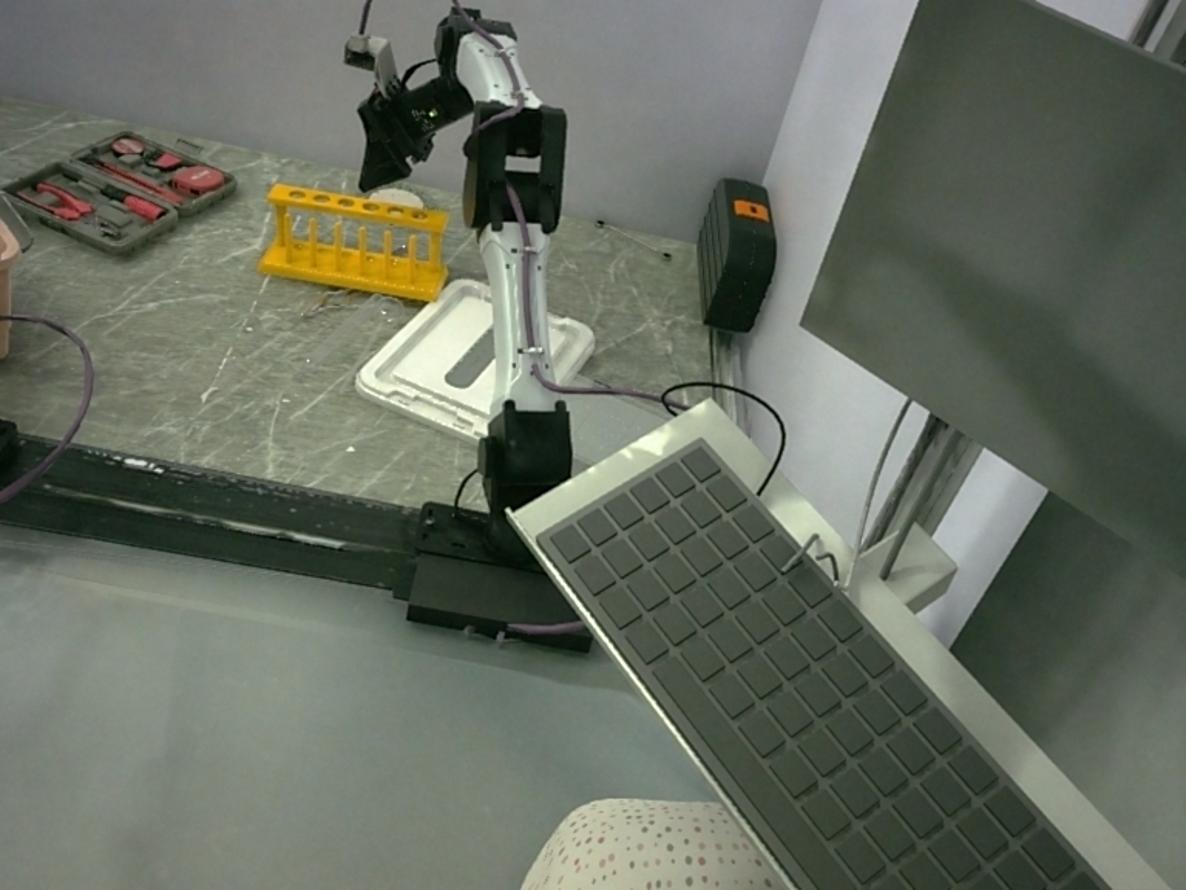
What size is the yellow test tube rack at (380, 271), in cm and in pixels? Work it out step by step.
True span ≈ 21.8 cm
Opposite edges: (276, 229), (439, 257)
Span in pixels = √((439 - 276)² + (257 - 229)²) = 165 px
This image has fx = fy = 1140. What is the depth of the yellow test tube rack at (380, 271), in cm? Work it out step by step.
Depth = focal length × true span / span in pixels = 1140 × 21.8 / 165 = 150.6 cm
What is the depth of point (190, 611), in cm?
105.4
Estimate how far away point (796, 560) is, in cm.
72.1
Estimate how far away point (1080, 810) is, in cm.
65.0
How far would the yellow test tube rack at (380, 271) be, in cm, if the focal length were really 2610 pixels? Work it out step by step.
Depth = focal length × true span / span in pixels = 2610 × 21.8 / 165 = 344.8 cm
